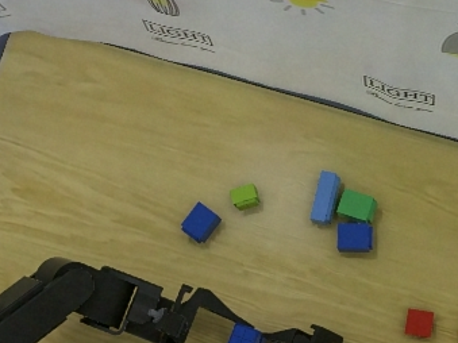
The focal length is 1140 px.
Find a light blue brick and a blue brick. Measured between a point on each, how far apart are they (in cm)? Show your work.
Light blue brick: pixel (322, 211), depth ≈ 143.4 cm
Blue brick: pixel (200, 222), depth ≈ 146.2 cm
Gap in the image plane ≈ 15.4 cm
Depth gap = 146.2 - 143.4 = 2.8 cm
Straight-line distance = sqrt(gap in the image plane^2 + depth gap^2) = sqrt(15.4^2 + 2.8^2) = 15.7 cm
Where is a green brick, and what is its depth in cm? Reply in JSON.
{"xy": [349, 207], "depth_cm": 142.8}
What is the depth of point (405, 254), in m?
1.436
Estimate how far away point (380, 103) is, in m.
1.414
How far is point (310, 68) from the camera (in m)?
1.387
